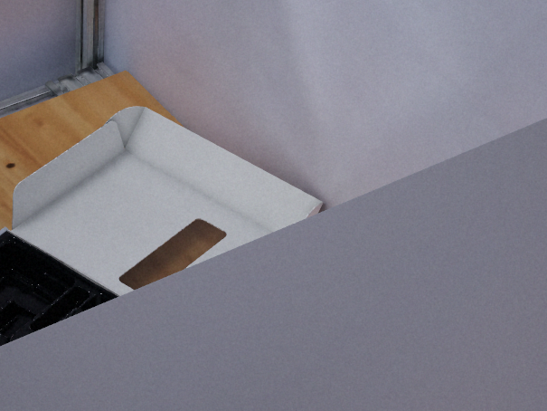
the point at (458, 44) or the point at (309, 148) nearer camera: point at (458, 44)
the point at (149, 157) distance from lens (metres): 2.48
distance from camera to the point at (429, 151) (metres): 2.18
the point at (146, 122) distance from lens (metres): 2.49
